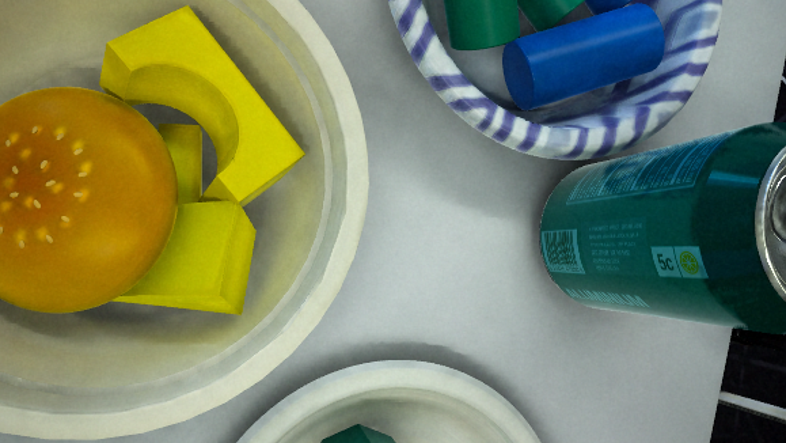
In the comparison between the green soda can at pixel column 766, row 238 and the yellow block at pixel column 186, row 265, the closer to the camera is the green soda can.
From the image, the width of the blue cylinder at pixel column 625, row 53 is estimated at 2.9 centimetres.
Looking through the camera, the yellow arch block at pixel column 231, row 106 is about 19.8 centimetres away.
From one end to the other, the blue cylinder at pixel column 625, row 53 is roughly 6.5 centimetres.
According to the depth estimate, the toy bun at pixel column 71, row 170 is 18.4 centimetres from the camera.
